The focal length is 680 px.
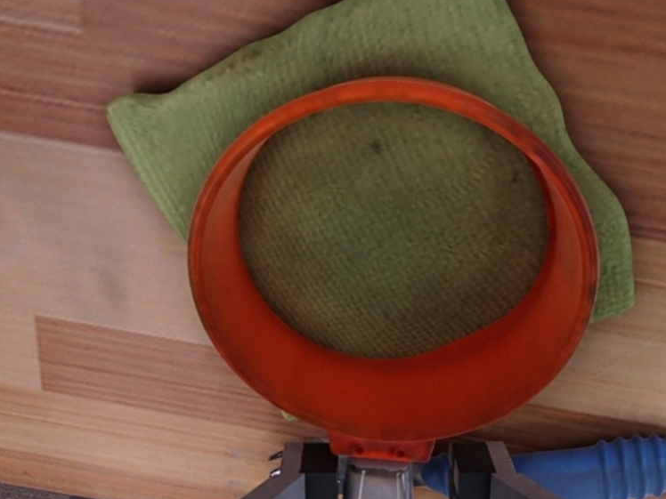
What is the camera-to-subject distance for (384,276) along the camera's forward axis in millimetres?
172

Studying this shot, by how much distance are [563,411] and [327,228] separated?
0.096m

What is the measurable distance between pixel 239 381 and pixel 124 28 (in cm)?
10.9

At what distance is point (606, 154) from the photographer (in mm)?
164

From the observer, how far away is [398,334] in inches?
7.17

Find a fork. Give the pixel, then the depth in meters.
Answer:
[574,483], 0.194 meters

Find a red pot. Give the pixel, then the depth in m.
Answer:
(483, 384), 0.170 m

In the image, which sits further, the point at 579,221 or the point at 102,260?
the point at 102,260

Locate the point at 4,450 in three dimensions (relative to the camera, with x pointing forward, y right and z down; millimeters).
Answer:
(242, -115, 71)

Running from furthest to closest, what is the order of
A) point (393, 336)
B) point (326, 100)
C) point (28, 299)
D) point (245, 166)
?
point (28, 299), point (393, 336), point (245, 166), point (326, 100)

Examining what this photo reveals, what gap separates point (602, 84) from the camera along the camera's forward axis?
0.515ft

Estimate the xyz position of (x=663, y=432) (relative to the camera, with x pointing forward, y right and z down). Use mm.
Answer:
(201, 100, 55)

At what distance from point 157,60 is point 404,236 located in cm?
7.5

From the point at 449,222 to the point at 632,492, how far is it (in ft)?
0.337

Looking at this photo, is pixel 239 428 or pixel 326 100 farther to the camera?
pixel 239 428

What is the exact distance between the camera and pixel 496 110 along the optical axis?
5.06 inches

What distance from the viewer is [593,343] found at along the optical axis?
0.190 metres

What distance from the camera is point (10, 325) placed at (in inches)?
8.46

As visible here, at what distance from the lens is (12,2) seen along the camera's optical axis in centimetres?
16.7
